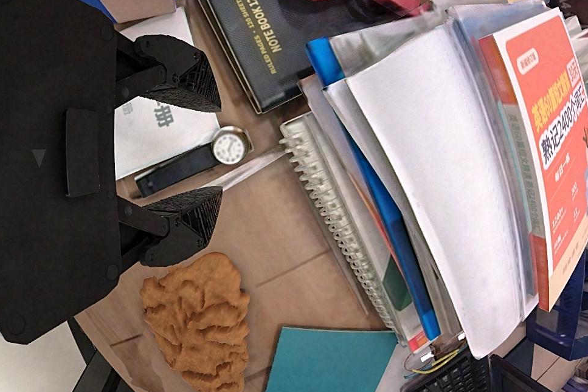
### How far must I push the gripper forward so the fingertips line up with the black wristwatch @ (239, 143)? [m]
roughly 0.060 metres

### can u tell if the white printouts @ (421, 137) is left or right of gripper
right

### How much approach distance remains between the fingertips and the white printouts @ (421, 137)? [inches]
roughly 0.2 inches

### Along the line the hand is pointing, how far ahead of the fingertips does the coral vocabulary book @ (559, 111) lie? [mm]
roughly 26 millimetres

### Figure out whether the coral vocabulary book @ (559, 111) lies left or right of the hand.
right

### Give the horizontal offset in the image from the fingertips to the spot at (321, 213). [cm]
6.6 centimetres to the right

